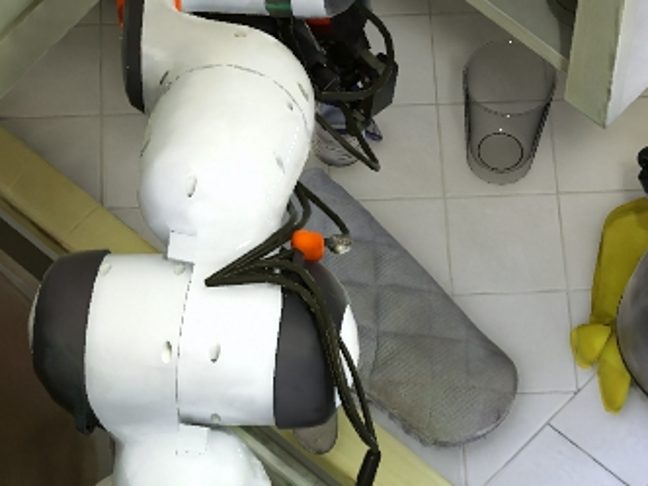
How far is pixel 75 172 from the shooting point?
117.48 inches

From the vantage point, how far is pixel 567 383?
2871 millimetres

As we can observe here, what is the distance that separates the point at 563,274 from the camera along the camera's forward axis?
9.630 ft

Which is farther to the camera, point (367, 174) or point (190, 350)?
point (367, 174)

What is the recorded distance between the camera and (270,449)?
9.625ft

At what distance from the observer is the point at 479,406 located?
2.817m

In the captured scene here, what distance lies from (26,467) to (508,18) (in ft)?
3.420

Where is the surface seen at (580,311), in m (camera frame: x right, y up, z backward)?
(0.241, -0.064, -2.913)

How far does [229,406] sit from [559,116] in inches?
42.48

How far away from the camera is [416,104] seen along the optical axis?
3.036 m

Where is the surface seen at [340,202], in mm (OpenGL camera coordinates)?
(16, 39, -2922)

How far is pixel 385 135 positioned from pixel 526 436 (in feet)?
1.160

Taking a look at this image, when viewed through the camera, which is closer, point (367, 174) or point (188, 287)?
point (188, 287)

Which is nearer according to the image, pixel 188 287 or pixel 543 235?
pixel 188 287

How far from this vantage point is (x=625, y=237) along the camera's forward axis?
2.941 m

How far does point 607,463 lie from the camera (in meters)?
2.827

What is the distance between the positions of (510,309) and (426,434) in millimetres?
174

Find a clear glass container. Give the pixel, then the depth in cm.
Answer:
(500, 125), 288.2 cm
